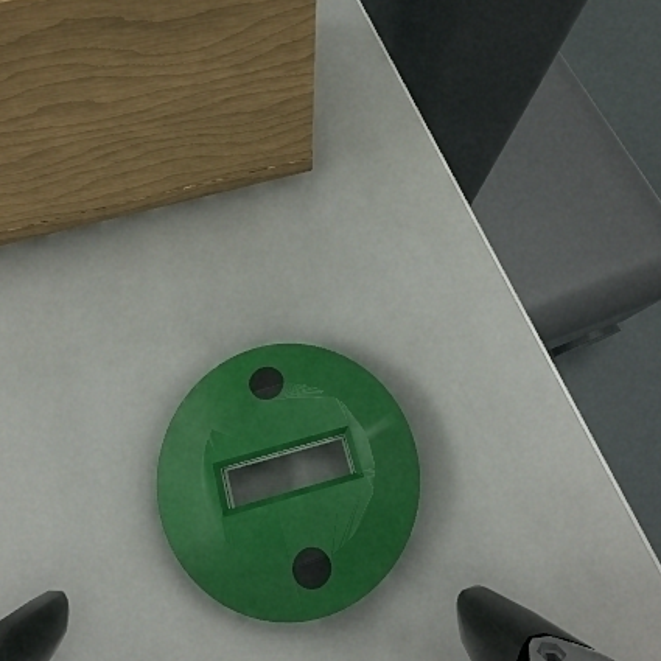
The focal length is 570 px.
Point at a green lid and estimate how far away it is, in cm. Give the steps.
Position in the image: (277, 391)
Edge pixels: (157, 482), (419, 482)
Apparent span = 419 − 157 = 262 px
Physical span ≈ 6.5 cm
Distance from the camera = focal length × physical span / apparent span = 570 × 6.5 / 262 = 14.1 cm
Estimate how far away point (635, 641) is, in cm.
14.0
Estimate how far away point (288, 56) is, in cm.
13.7
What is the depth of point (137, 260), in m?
0.177
